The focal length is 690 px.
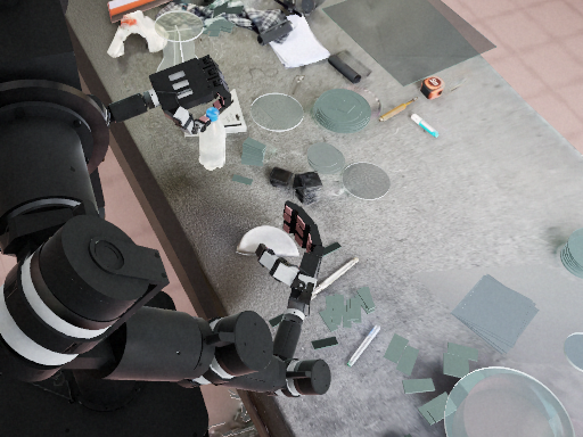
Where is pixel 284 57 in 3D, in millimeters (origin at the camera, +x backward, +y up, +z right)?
(-2369, 557, -26)

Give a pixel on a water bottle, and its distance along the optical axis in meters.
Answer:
(211, 157), 1.905 meters

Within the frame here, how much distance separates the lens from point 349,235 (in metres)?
1.938

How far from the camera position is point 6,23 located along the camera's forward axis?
0.945m

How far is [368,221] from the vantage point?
197.4cm

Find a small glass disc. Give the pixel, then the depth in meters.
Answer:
(325, 150), 2.104 meters

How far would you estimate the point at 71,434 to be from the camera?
1915 millimetres

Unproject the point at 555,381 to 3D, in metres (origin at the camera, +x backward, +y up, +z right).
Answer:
(-1.718, -0.410, 0.661)

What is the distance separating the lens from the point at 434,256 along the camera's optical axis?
1.919 meters

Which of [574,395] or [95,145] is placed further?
[574,395]

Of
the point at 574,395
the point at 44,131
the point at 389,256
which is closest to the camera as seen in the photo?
the point at 44,131

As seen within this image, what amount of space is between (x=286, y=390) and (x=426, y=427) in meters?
0.451

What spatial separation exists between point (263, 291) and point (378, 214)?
43.1 cm

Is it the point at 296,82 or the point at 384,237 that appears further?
the point at 296,82

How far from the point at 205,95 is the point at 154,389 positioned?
0.890 metres

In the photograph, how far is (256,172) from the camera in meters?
2.048

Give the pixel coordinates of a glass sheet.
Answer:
(505,302)

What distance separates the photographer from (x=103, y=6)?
2.457 meters

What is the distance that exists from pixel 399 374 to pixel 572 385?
0.439 m

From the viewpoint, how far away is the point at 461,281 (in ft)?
6.156

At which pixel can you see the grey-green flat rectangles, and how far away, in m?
(408, 361), 1.710 m

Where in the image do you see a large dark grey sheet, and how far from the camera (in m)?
(391, 38), 2.489 m
